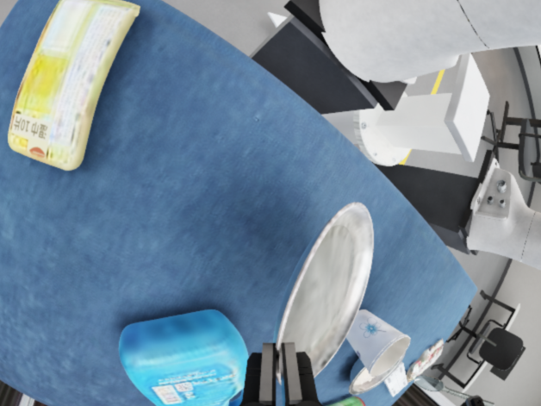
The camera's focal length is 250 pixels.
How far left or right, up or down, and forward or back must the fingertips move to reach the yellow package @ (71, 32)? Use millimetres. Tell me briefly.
I'd say 164 mm left, 205 mm up and 63 mm forward.

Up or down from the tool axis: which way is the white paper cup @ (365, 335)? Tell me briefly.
The gripper should go down.

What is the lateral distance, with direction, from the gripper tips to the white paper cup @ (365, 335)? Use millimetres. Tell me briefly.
Should be 124 mm right.

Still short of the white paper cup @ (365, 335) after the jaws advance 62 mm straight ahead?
Yes.

